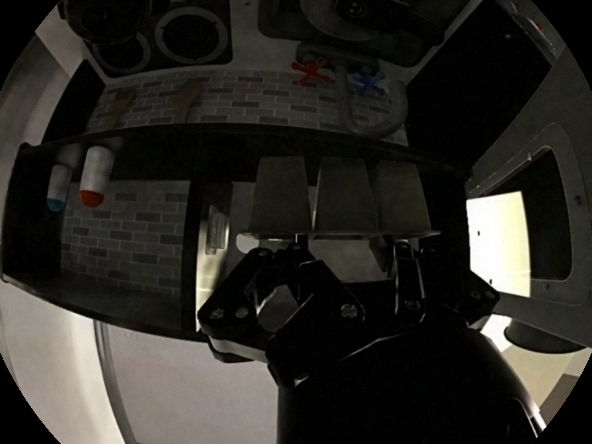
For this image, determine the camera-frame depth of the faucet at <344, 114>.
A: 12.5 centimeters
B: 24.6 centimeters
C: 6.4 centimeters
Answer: B: 24.6 centimeters
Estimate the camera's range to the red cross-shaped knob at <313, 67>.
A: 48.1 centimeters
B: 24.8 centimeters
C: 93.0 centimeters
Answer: B: 24.8 centimeters
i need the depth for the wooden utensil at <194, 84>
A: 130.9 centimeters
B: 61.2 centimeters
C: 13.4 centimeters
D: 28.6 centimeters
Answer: D: 28.6 centimeters
